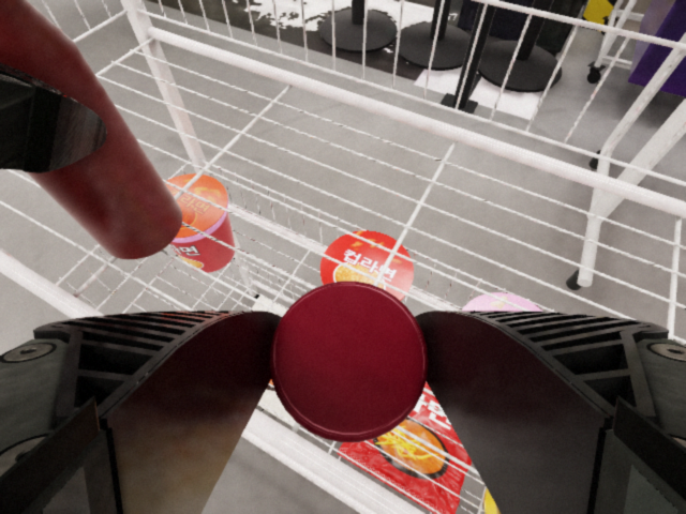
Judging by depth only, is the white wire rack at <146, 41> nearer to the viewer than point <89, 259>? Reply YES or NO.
YES.
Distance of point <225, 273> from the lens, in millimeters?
918 mm.
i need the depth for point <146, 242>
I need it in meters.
0.217 m.
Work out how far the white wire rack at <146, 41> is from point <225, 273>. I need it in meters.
0.593 m.
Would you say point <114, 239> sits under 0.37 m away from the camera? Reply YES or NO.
YES.
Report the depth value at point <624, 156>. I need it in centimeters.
112.4 cm.
